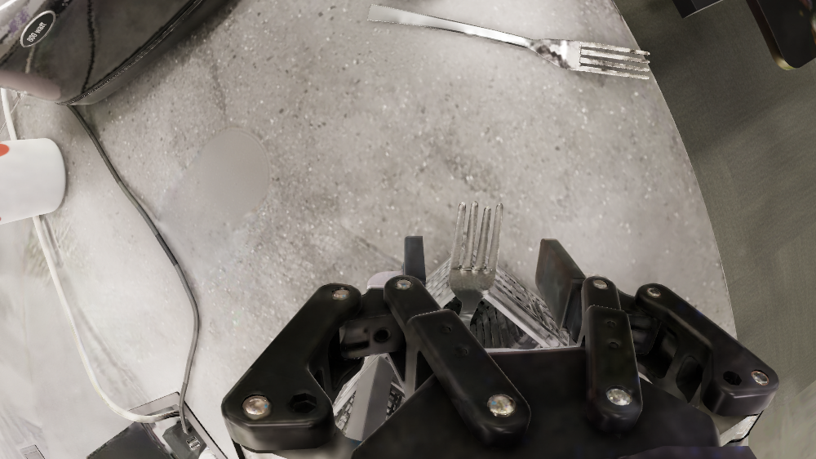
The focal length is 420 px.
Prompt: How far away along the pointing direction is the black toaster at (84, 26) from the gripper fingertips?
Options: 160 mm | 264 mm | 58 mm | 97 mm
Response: 97 mm

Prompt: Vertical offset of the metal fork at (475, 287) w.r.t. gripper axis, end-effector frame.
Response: 20 mm down.

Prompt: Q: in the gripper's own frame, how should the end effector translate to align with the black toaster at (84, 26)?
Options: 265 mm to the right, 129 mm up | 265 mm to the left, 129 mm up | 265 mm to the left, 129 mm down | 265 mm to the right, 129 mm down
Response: 265 mm to the left, 129 mm up

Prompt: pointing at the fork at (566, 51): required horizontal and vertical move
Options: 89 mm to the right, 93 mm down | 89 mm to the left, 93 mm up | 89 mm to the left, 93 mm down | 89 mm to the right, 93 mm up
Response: 89 mm to the right, 93 mm up

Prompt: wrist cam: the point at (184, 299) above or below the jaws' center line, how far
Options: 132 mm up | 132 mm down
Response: 132 mm down

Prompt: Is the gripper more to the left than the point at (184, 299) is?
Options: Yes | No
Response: No

